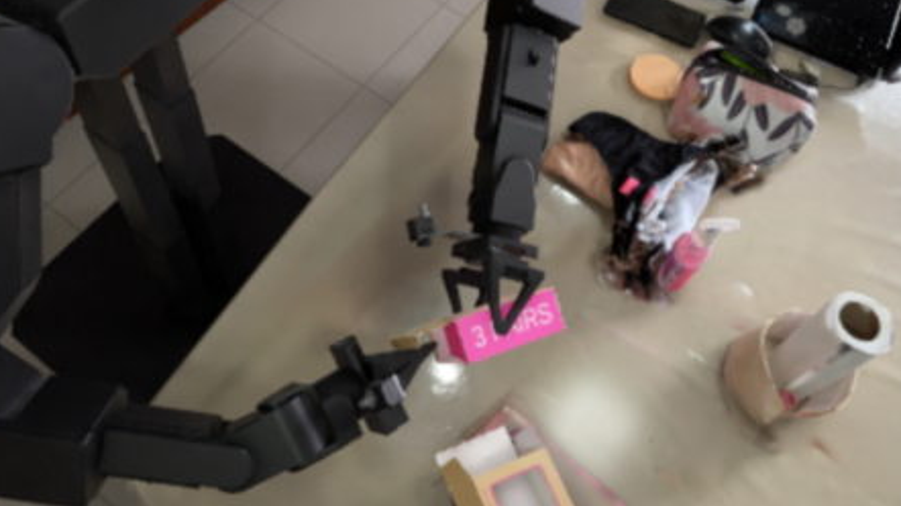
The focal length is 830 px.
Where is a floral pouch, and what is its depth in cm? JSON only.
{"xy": [726, 96], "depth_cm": 122.8}
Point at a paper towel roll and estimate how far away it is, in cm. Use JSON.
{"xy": [834, 343], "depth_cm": 93.2}
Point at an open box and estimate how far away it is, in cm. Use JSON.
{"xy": [469, 331], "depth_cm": 86.8}
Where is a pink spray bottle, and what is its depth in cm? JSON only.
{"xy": [694, 256], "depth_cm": 107.0}
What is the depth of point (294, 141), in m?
2.22
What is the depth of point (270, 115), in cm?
226.0
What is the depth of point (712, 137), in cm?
124.3
